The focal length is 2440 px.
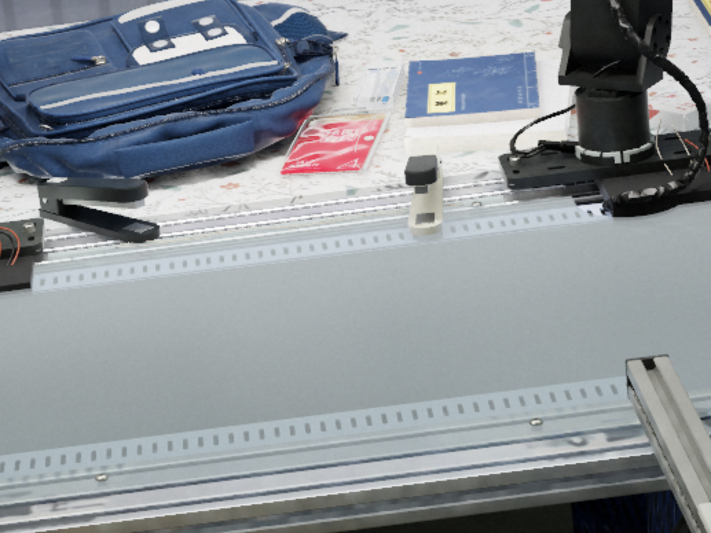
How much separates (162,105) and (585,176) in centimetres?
41.2

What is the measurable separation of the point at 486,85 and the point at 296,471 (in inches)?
29.13

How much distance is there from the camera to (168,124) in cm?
223.7

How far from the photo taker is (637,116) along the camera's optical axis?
211.3 centimetres

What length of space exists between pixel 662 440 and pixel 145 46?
104.6 centimetres

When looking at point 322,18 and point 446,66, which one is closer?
point 446,66

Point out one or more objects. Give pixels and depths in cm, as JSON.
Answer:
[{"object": "navy blue backpack", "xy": [208, 58], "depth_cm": 243.9}, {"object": "black stapler", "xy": [95, 191], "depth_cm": 213.7}]

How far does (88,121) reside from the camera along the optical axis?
2.288 meters

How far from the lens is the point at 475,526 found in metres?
3.193

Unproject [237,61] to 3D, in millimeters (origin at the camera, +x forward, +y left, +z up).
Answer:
(2412, 117, 204)

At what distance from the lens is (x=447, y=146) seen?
88.64 inches

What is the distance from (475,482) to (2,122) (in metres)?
0.904

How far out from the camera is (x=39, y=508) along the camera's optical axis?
167.1cm

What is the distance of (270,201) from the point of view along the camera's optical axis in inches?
86.28

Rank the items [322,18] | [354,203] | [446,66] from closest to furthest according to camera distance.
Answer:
[354,203] < [446,66] < [322,18]

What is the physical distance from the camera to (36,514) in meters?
1.664

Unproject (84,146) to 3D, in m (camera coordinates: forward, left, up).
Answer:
(2.237, 0.249, 0.111)

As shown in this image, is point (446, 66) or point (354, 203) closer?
point (354, 203)
